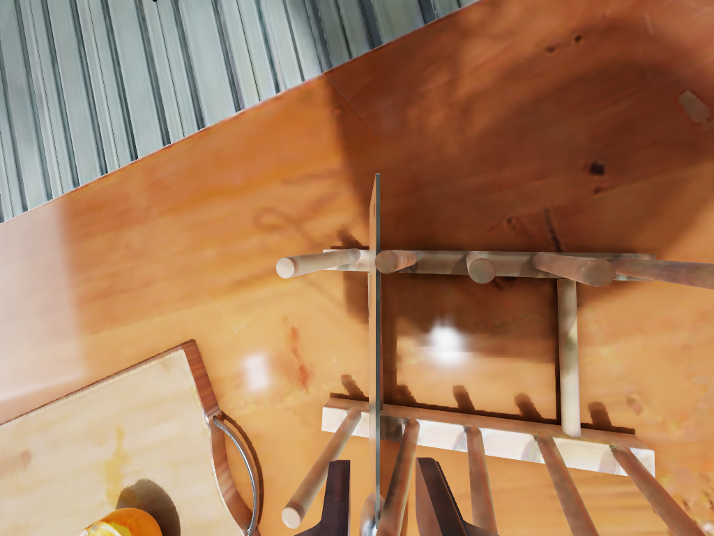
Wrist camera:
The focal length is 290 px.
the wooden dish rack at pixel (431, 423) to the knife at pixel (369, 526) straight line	83 mm.
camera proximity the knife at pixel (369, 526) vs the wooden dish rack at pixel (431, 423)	The knife.
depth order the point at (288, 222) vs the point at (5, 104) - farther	The point at (5, 104).
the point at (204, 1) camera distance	287 mm.
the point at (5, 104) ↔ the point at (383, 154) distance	495 mm.
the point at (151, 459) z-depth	274 mm.
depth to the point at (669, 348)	185 mm.
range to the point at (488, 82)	214 mm.
